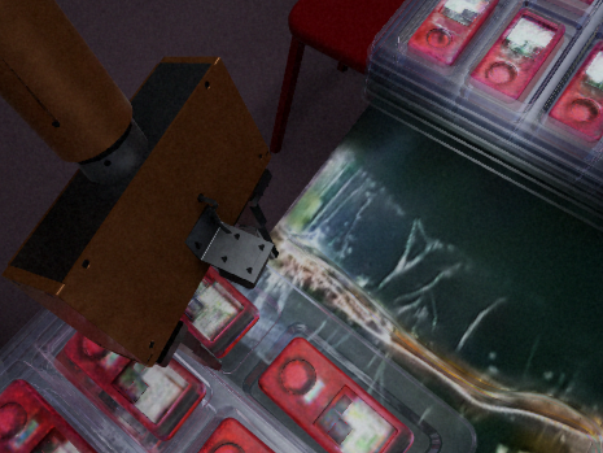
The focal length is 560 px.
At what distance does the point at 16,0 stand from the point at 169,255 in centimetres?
14.2

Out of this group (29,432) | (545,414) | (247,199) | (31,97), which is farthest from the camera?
(545,414)

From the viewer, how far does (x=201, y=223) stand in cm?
31.5

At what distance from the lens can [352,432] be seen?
0.408 m

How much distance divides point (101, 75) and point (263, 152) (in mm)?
134

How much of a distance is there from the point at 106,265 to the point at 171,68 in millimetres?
124

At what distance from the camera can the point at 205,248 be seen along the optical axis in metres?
0.321

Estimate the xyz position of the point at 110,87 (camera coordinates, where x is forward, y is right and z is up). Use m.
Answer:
(0.251, -0.087, 0.063)

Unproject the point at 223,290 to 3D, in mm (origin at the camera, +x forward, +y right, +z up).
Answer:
(451, -63, -51)

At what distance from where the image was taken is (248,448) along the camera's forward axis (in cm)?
39.9

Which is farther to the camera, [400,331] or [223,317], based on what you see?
[400,331]

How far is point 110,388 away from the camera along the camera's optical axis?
16.37 inches

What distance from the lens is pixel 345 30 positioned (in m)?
1.067

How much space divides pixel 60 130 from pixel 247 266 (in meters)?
0.126

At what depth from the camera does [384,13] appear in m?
1.083

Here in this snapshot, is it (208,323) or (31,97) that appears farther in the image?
(208,323)

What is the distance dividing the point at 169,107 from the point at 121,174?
0.049 metres

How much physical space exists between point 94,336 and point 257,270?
9.6 cm

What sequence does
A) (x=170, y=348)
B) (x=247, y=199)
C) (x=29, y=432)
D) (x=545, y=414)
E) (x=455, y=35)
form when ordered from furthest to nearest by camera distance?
(x=455, y=35)
(x=545, y=414)
(x=29, y=432)
(x=247, y=199)
(x=170, y=348)

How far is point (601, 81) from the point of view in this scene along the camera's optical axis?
570 millimetres

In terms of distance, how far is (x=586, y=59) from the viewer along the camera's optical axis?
57.8cm

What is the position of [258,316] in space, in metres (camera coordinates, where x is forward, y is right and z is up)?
(0.442, -0.034, -0.071)

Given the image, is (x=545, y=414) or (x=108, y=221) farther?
(x=545, y=414)
